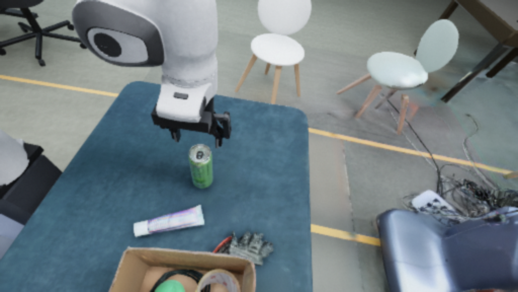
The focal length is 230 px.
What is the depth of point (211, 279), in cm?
51.1
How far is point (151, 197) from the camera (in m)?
0.639
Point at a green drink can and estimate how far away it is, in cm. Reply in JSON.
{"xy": [199, 168], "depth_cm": 58.0}
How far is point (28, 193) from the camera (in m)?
0.646
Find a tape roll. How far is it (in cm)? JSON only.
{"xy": [230, 280], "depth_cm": 50.5}
